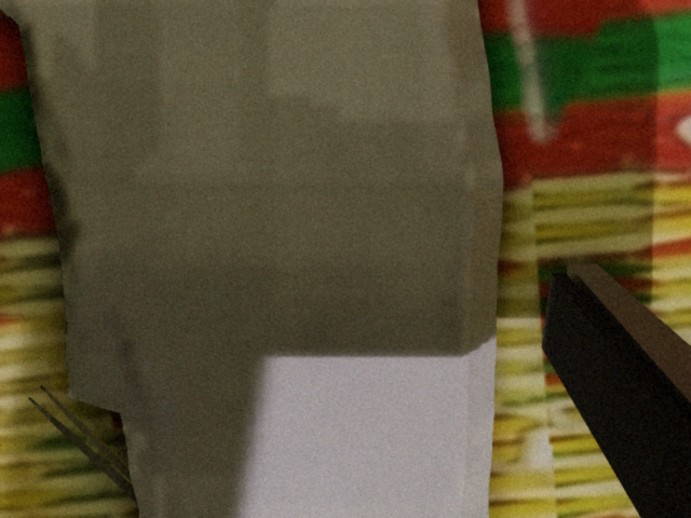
Operator: Give me the depth of the point at (504, 71).
Robot: Somewhere near 10.1 centimeters.
Operator: Tell me how far it is between the point at (572, 253) and the point at (504, 71).
Robot: Somewhere around 3.2 centimeters.
Operator: depth from camera for the point at (572, 253)
Robot: Somewhere near 10.4 centimeters.
Operator: Checking: how far is the point at (443, 444) from my camera right now?
Robot: Looks like 9.8 centimeters.
Operator: Report the depth value at the point at (339, 321).
Robot: The point at (339, 321) sits about 9.6 centimeters away.
Operator: What's the camera depth reading for the point at (414, 274)?
Robot: Depth: 9.6 centimeters.
Operator: The point at (448, 305) — depth?
Robot: 9.6 centimeters or so.
